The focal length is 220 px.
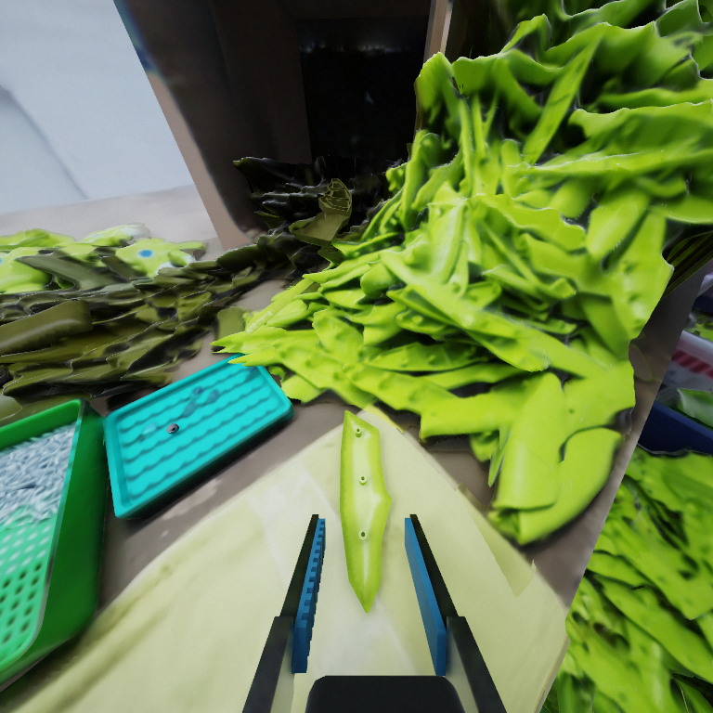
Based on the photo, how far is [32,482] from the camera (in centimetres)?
16.1

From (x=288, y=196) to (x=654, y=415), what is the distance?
802mm

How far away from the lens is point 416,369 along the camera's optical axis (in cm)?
22.3

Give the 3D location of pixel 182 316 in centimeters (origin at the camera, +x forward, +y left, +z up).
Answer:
(27.7, 21.4, 5.0)

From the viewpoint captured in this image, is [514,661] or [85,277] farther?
[85,277]

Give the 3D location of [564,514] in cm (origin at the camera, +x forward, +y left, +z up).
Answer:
(15.1, -14.0, -10.6)

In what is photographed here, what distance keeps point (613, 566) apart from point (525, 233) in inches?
18.94

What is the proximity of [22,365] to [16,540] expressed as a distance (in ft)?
0.477

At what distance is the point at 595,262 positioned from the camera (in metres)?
0.201

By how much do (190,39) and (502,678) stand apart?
66.0 centimetres

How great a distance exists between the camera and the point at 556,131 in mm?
244

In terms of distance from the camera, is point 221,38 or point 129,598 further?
point 221,38

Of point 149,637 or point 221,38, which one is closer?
point 149,637

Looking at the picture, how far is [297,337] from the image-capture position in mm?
248

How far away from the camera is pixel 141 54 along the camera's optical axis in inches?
10.53

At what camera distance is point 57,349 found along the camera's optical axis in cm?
21.0

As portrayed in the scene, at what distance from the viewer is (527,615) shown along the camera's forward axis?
12.5 centimetres
